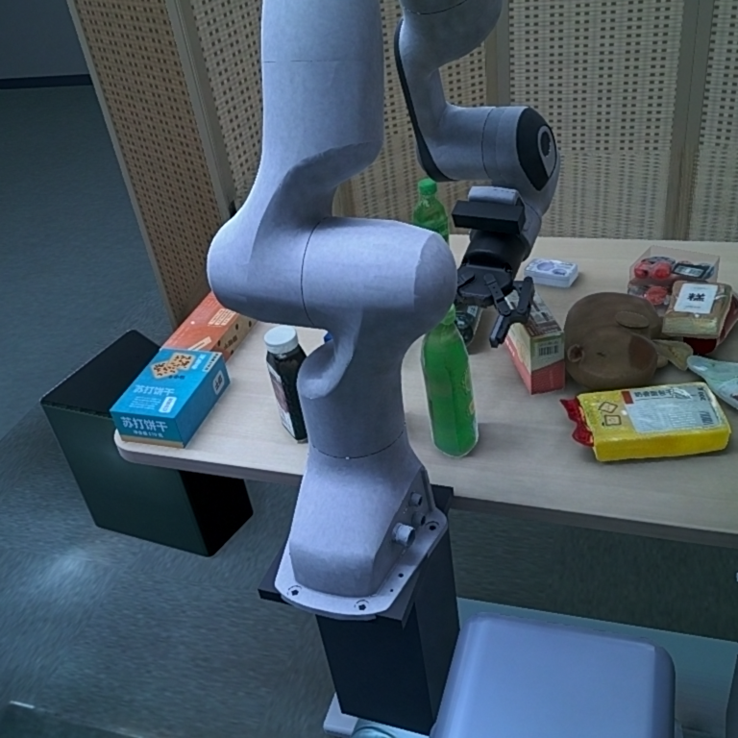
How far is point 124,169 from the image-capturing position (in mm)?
1990

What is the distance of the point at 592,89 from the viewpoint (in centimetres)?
210.5

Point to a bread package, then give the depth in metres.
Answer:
(704, 316), 1.106 metres

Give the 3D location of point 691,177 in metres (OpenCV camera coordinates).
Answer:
(0.838, -0.498, 2.137)

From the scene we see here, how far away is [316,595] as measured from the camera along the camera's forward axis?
35.22 inches

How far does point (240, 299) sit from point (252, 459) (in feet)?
1.247

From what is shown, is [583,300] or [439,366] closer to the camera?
[439,366]

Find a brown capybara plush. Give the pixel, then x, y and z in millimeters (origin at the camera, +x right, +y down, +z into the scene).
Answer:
(612,361), at (318, -9, 1074)

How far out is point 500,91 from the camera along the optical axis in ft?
7.180

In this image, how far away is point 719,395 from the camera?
107.9cm

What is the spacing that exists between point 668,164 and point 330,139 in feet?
5.538

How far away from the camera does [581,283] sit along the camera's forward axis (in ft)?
4.540

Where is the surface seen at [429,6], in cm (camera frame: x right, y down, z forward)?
(6.3, -38.2, 86.5)

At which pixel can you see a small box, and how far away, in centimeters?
(554, 275), 137.5 centimeters

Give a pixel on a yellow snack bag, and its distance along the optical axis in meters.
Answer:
[677, 432], 0.998 meters

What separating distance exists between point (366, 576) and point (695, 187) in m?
1.690

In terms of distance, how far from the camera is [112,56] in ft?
5.782

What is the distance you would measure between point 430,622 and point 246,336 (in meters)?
0.591

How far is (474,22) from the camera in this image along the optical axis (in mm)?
882

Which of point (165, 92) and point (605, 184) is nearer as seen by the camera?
point (165, 92)

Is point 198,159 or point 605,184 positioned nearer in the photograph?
point 198,159

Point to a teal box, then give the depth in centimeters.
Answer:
[184,382], 119.7 centimeters
